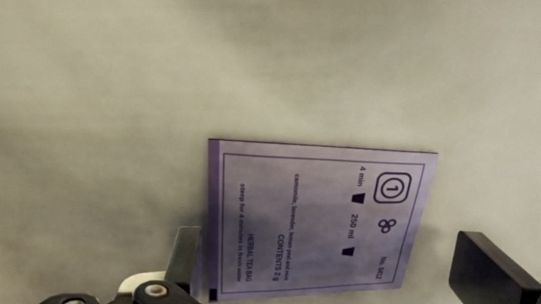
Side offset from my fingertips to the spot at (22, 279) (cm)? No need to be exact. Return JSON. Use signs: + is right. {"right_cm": -12}
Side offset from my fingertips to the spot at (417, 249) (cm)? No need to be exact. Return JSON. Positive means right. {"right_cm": 4}
